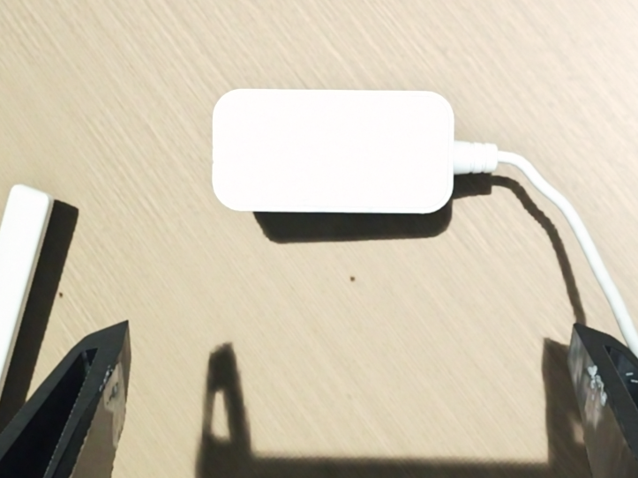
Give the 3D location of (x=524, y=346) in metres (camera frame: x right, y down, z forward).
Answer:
(0.056, 0.029, 0.244)

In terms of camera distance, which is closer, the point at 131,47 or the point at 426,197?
the point at 426,197

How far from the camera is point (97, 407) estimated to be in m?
0.151

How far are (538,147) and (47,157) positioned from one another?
0.517 feet

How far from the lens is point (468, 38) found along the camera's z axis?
0.809 feet

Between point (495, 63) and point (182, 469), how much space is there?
0.155 m

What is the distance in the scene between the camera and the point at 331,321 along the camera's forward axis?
0.866 feet

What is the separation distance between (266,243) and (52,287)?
79 millimetres

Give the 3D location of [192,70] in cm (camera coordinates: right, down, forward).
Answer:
(-3.8, -5.1, 27.7)

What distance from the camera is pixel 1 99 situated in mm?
304

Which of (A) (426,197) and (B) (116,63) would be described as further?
(B) (116,63)

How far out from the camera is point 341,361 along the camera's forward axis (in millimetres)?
263

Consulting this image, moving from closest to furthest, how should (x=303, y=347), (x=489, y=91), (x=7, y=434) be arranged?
(x=7, y=434) → (x=489, y=91) → (x=303, y=347)

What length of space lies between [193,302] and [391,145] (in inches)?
3.89

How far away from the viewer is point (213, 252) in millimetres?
277

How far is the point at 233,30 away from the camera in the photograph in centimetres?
27.2

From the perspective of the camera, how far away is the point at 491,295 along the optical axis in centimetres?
24.7
